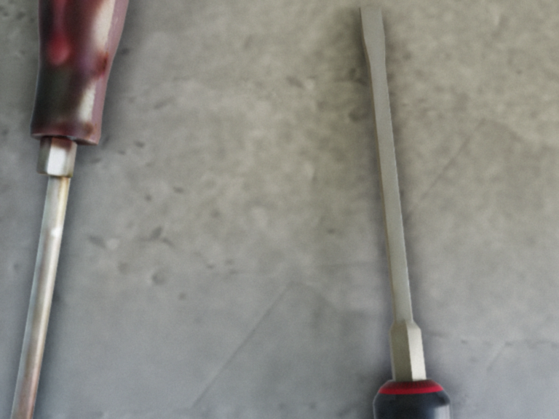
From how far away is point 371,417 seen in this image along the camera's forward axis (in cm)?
20.5

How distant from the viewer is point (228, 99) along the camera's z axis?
0.224 metres

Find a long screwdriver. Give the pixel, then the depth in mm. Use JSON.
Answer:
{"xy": [76, 118], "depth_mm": 199}

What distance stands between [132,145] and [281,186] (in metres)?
0.059

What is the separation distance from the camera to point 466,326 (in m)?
0.209

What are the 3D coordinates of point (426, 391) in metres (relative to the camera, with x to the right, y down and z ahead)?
(0.047, 0.058, 0.185)

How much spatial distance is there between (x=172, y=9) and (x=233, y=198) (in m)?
0.080

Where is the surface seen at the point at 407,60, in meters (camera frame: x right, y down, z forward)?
(0.049, -0.058, 0.226)

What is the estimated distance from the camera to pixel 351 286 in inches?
8.35

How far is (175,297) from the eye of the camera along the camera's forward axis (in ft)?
0.696

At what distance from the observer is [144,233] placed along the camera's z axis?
8.50 inches

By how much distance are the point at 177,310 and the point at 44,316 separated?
4.5cm

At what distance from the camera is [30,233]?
0.710 feet

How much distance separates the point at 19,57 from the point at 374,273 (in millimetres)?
160

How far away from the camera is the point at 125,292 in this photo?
0.213 metres
